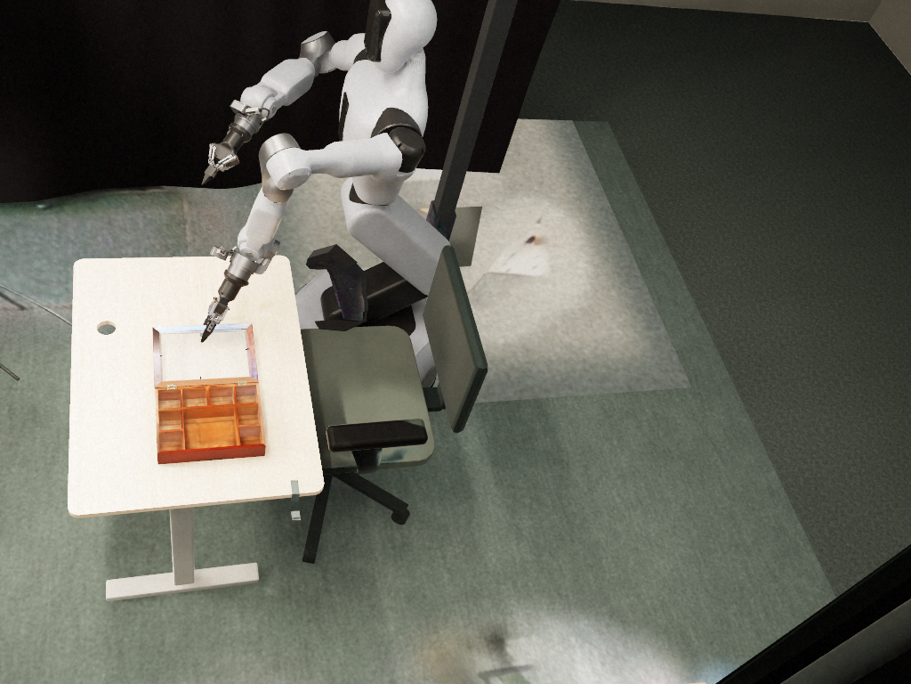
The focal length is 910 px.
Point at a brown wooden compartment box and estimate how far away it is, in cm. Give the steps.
Location: (220, 401)
Edge pixels: (154, 395), (259, 390)
Apparent span = √((259 - 154)² + (395 - 390)²) = 105 px
Physical span ≈ 25.9 cm
Depth = focal length × physical span / apparent span = 910 × 25.9 / 105 = 224.5 cm
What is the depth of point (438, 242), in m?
2.958
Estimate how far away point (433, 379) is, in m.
3.295
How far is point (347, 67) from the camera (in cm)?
260.5
